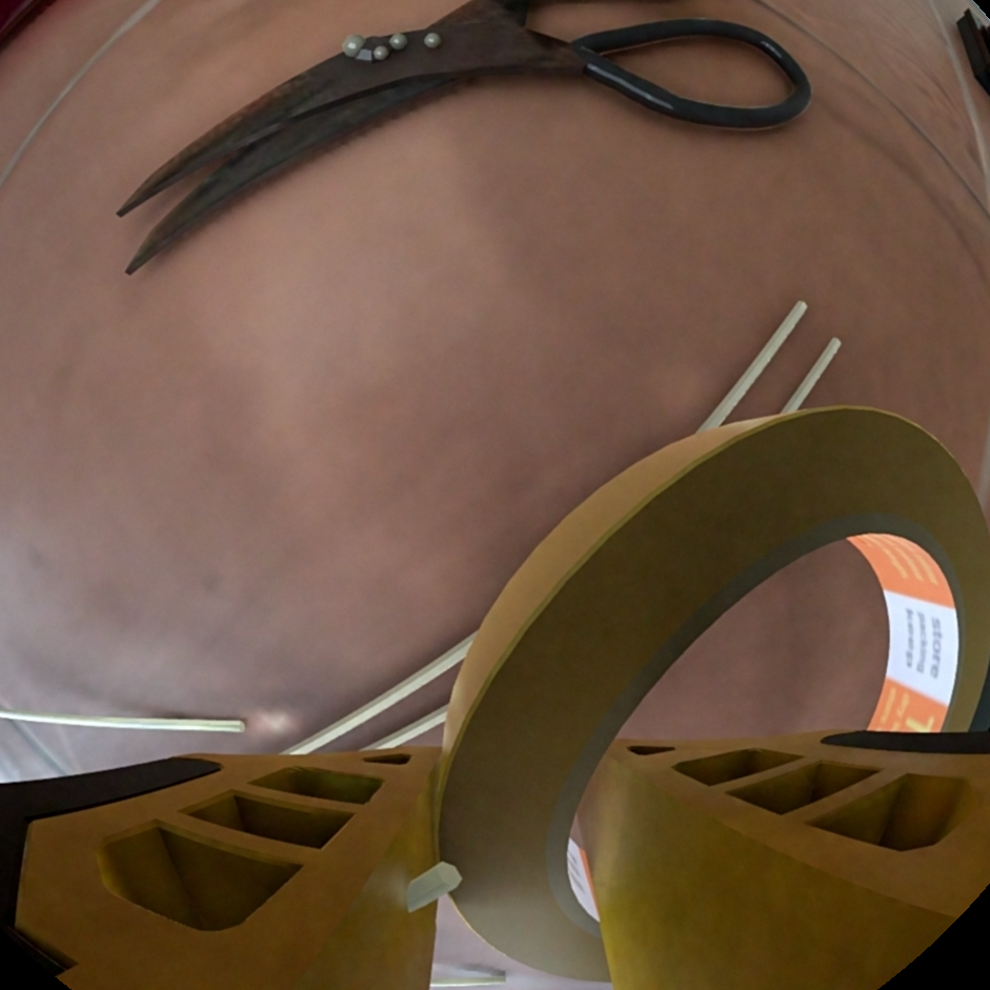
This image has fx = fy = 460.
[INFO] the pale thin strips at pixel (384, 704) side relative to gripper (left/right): left
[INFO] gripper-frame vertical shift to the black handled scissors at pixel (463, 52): up 155 millimeters
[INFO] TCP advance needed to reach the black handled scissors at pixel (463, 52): 24 millimeters
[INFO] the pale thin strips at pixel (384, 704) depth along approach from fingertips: 30 millimeters
